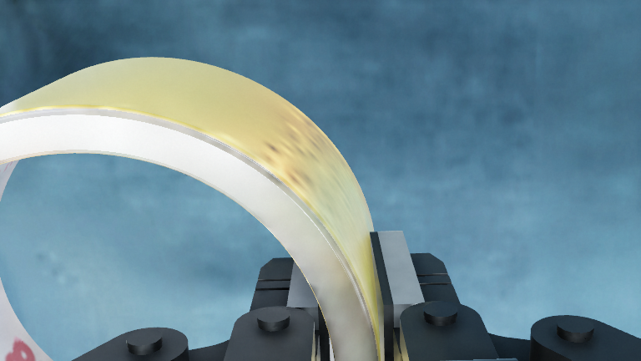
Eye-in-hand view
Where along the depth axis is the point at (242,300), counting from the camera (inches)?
9.5 in
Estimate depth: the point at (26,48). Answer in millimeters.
220 mm
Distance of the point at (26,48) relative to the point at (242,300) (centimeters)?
9.8 cm
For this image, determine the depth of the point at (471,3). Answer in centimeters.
21.5 cm
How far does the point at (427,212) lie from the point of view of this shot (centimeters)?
23.2 cm
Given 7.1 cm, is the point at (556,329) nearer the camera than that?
no
